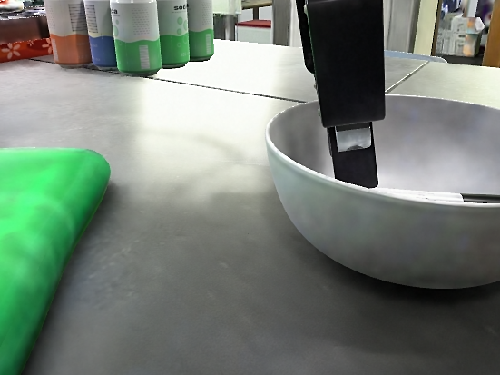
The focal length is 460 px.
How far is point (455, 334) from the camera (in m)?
0.210
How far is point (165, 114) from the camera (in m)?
0.516
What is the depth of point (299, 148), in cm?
31.0
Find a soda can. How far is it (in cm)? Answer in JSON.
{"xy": [132, 58], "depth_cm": 66.8}
